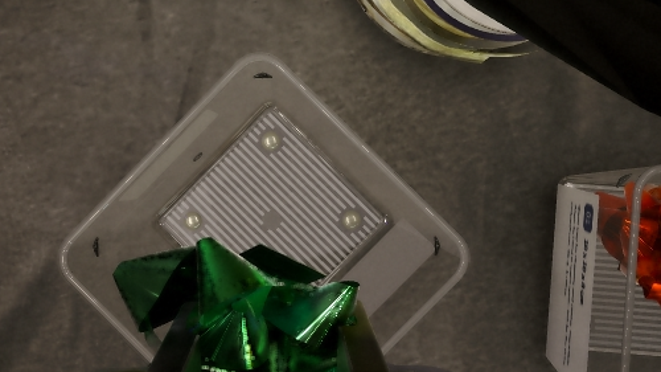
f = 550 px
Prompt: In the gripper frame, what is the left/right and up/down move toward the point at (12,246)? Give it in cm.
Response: left: 12.5; down: 1.0

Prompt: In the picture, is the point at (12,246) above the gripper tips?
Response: yes

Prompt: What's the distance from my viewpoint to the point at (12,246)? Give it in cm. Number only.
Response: 26.1

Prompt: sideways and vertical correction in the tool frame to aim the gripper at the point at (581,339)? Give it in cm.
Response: right: 11.6; down: 3.3

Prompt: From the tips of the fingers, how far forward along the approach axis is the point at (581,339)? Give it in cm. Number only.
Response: 8.6

